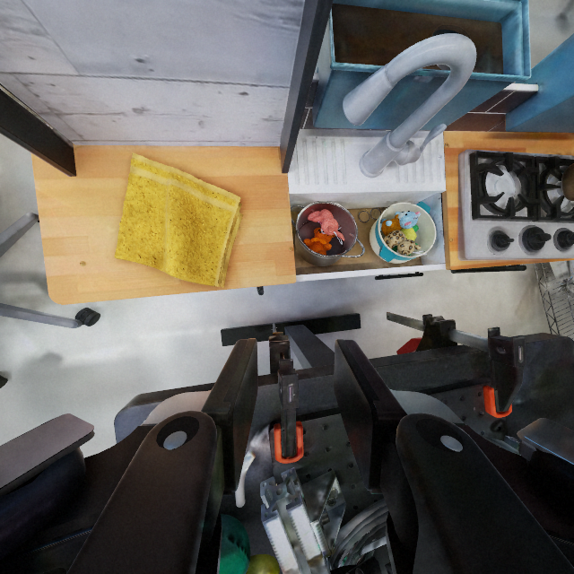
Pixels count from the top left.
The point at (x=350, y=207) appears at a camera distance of 52 cm.
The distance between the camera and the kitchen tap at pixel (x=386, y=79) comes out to 23 cm.
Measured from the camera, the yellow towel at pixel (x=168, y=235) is 34 cm away.
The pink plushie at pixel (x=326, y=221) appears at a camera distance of 44 cm.
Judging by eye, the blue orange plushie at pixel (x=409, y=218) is 45 cm from the camera.
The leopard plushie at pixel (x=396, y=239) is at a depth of 46 cm.
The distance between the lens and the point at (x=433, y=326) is 35 cm.
